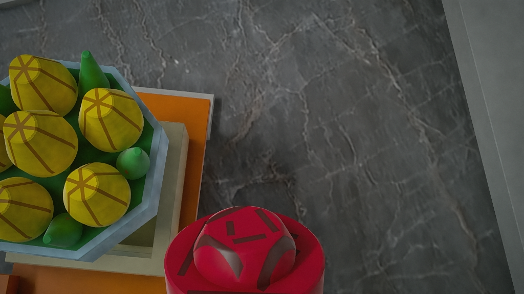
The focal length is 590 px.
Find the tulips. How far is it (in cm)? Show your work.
Pixel: (114, 156)
Edges: (84, 51), (84, 261)
Size in the image = 261 - 51 = 210 px
Physical size ~ 5.0 cm
Depth = focal length * physical size / size in the image = 590 * 5.0 / 210 = 14.0 cm
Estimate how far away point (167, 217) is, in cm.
18.6
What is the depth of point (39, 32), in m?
0.267
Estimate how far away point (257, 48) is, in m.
0.269
